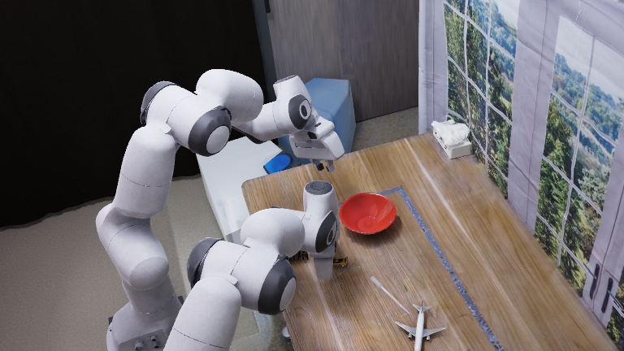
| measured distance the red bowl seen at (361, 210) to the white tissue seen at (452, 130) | 0.42 metres |
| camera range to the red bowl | 2.03 metres |
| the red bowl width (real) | 0.16 metres |
